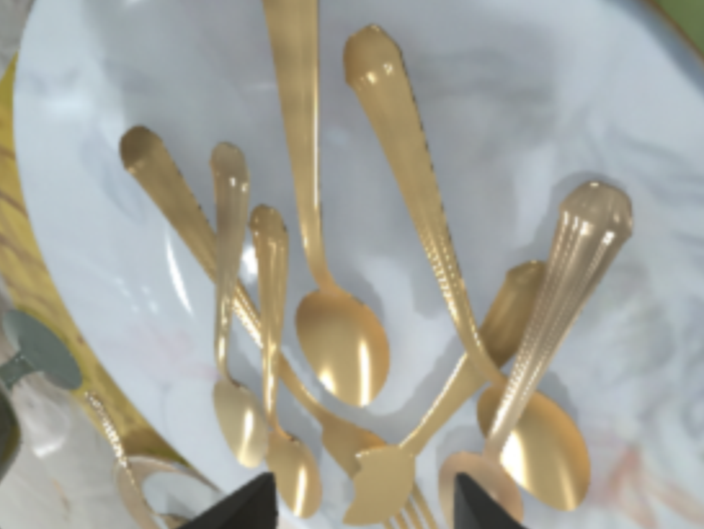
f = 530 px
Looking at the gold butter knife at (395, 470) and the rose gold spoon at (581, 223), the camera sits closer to the rose gold spoon.
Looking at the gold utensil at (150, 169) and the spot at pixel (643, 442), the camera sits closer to the spot at pixel (643, 442).
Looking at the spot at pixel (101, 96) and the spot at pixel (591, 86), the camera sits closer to the spot at pixel (591, 86).
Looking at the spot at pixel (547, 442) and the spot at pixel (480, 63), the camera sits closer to the spot at pixel (480, 63).
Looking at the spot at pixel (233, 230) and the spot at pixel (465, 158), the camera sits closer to the spot at pixel (465, 158).
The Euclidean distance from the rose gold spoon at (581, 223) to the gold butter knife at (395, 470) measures 4.9 inches.
